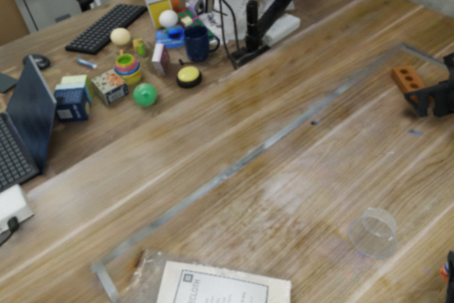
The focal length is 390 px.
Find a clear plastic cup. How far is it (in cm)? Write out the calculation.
Position in the image: (378, 240)
Opposite edges: (348, 233), (396, 233)
Apparent size = 396 - 348 = 48 px
Actual size: about 9.0 cm
Depth = focal length * actual size / apparent size = 390 * 9.0 / 48 = 73.1 cm
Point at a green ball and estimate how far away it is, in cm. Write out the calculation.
Position in the image: (143, 94)
Opposite edges: (133, 94), (156, 94)
Apparent size = 156 - 133 = 23 px
Actual size: about 6.9 cm
Depth = focal length * actual size / apparent size = 390 * 6.9 / 23 = 117.0 cm
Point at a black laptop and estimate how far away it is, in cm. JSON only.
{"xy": [16, 160], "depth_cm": 107.8}
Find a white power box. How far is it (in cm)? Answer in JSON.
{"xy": [0, 207], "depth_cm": 86.2}
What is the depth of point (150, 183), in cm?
91.9
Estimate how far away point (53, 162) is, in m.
1.076
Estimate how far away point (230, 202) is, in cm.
86.2
